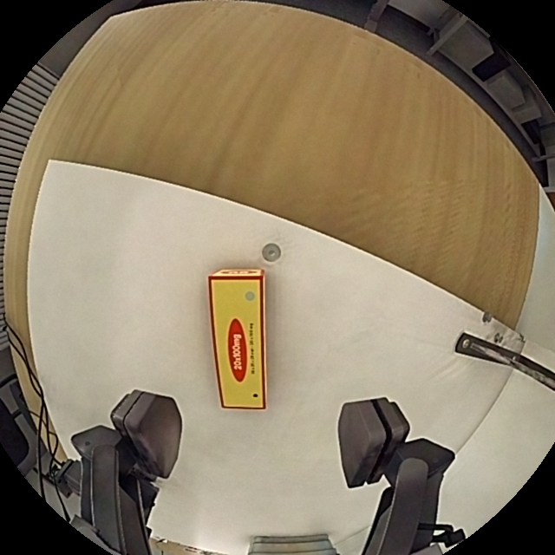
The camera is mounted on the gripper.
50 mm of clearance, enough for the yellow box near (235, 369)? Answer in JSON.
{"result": true}
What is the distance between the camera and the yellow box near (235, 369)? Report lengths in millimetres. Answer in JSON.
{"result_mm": 112}
